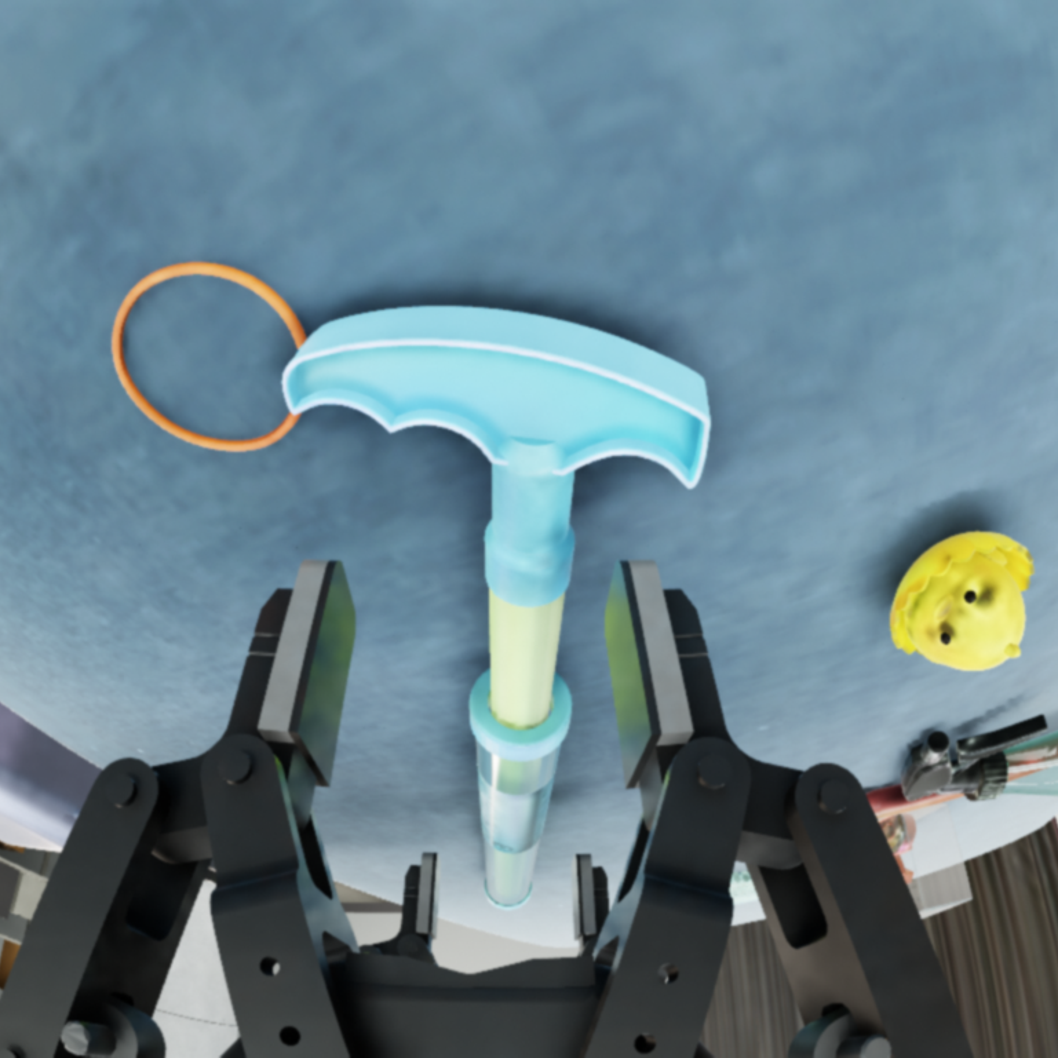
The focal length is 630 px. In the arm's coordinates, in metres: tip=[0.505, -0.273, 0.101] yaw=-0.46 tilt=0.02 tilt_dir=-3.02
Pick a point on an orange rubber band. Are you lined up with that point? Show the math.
Orange rubber band: pixel (116, 347)
Going straight down, the gripper lands at: (483, 488)
Error right in the picture ≈ -0.076 m
Error up in the picture ≈ 0.041 m
Picture right, in the arm's axes = (cos(yaw), sin(yaw)) = (cos(-0.46), sin(-0.46)) = (0.896, -0.444)
Picture up, in the arm's axes = (-sin(yaw), cos(yaw)) = (0.444, 0.896)
Move = error right · picture right + error up · picture up = -0.076 · (0.896, -0.444) + 0.041 · (0.444, 0.896) = (-0.050, 0.070) m
Target = tip + move = (0.505, -0.273) + (-0.050, 0.070) = (0.455, -0.203) m
Distance to move = √((-0.050)² + 0.070²) = 0.086 m
Lined up (within 0.02 m)? 0.086 ≥ 0.02, so no
